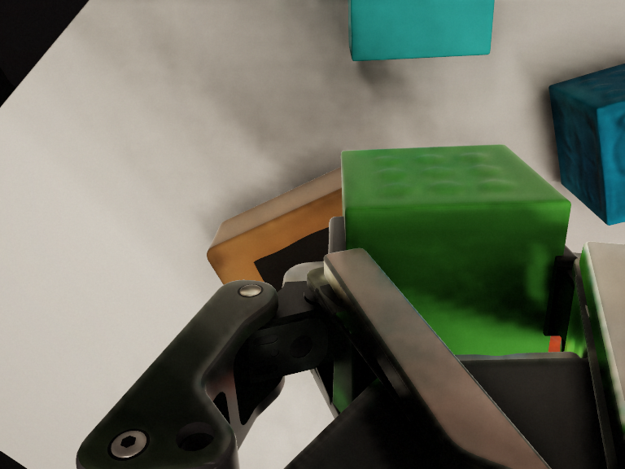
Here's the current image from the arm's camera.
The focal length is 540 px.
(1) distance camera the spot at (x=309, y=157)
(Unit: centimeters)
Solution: 28.6 centimeters
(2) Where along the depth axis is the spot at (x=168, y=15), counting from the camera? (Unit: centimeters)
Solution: 25.9 centimeters
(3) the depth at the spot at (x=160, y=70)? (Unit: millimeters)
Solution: 270 millimeters
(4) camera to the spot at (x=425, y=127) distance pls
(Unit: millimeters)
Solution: 277 millimeters
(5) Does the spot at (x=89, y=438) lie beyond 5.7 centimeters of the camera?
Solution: yes
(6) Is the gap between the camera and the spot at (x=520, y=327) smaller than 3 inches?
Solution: no
